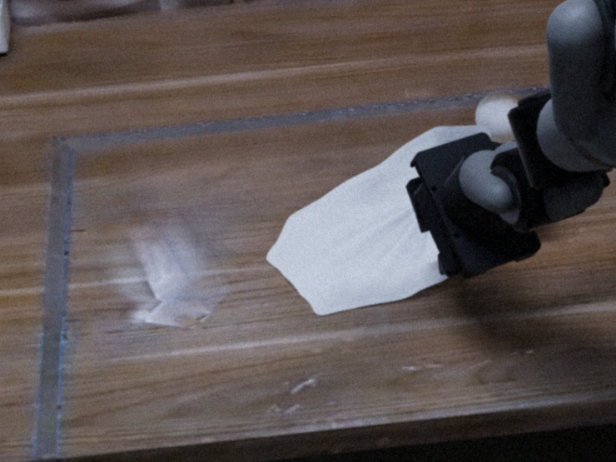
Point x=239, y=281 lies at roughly 1.4 m from the camera.
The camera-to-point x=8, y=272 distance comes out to 1.5 m.
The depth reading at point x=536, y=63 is 1.7 m.
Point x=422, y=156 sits 1.3 m from the camera.
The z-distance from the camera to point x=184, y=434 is 1.3 m.
